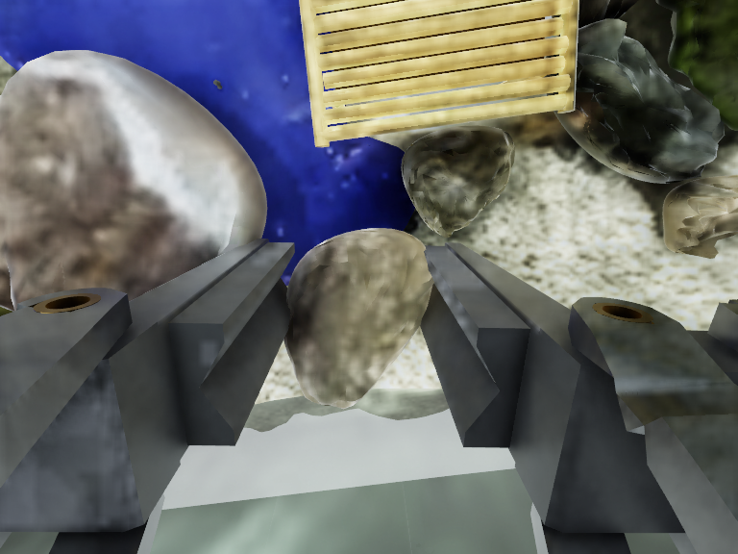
Going straight from the tan bamboo bridge deck near column 440, row 44 to the dark grey rock near column 655, row 135 covers 2.4 inches.
From the lens, the tan bamboo bridge deck near column 440, row 44 is about 2.8 inches away.
The z-distance from the camera to the spot at column 721, row 275 is 4.1 inches.
Looking through the camera, the dark grey rock near column 655, row 135 is about 3.5 inches away.
The distance from the camera to the spot at column 323, row 312 is 3.7 inches.
distance from the spot at column 35, row 138 to the spot at column 332, row 139 is roughly 2.5 inches
